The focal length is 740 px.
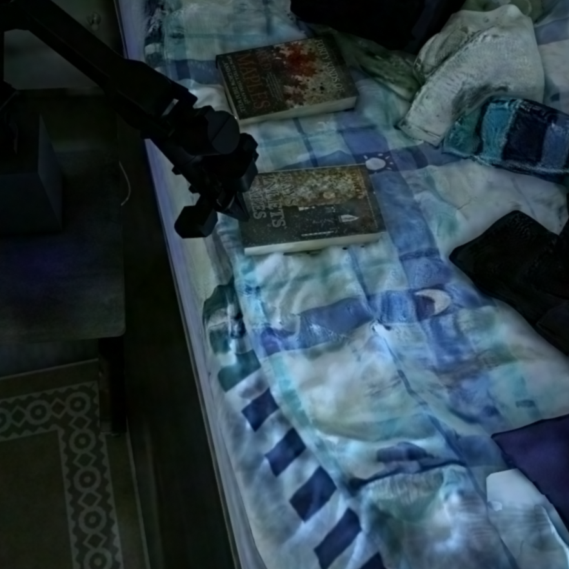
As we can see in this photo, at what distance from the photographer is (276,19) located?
1502mm

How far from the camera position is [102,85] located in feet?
3.274

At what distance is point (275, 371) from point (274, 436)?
4.16 inches

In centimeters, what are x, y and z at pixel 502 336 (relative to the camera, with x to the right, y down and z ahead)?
(35.7, 8.5, 120.5)

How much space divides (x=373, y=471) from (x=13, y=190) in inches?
32.44

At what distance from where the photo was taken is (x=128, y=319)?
2261 mm

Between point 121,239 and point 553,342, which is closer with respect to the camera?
point 553,342

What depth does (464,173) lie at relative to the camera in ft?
4.472

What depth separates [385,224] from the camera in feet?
4.279

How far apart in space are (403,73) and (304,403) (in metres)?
0.708

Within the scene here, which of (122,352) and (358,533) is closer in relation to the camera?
(358,533)

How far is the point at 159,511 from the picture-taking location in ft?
6.576

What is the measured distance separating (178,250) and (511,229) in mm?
587

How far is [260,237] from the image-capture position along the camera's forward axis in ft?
3.980

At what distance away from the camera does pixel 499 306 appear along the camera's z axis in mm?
1251

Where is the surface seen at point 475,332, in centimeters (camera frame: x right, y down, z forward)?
(31.1, 7.9, 120.4)

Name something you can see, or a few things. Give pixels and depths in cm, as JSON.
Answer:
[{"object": "book", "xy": [297, 197], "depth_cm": 126.5}, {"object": "white cloth", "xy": [482, 65], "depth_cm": 141.3}, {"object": "dark purple cloth", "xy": [559, 444], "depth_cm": 108.1}]

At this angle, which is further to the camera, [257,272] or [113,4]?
[113,4]
